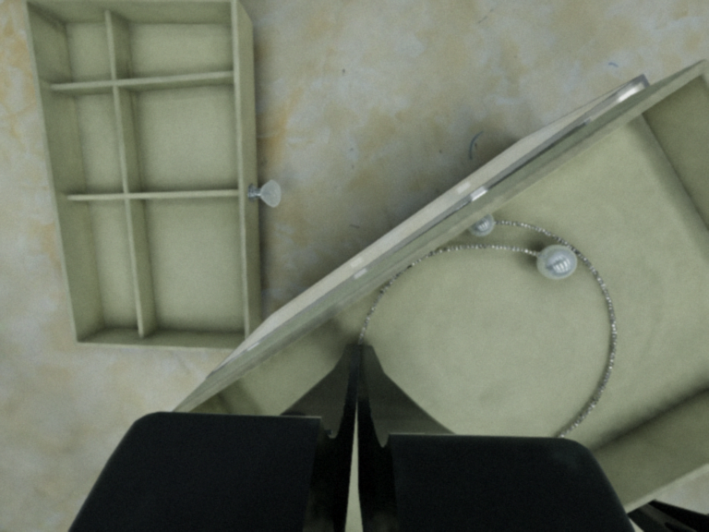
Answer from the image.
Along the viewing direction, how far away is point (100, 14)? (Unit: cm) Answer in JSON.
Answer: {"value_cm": 20.8}
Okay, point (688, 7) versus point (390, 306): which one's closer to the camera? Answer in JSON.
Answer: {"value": "point (390, 306)"}
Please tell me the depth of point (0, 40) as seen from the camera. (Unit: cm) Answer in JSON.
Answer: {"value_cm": 24.0}
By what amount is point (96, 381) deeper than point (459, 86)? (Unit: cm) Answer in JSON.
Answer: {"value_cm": 4.3}
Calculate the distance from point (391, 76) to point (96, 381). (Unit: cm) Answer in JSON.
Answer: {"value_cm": 34.3}
